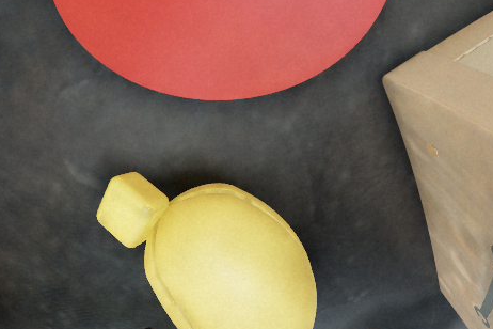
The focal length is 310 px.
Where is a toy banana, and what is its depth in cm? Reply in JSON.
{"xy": [212, 230], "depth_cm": 4.6}
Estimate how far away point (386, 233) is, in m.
0.10
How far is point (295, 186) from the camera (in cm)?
7.5
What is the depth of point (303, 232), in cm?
8.6
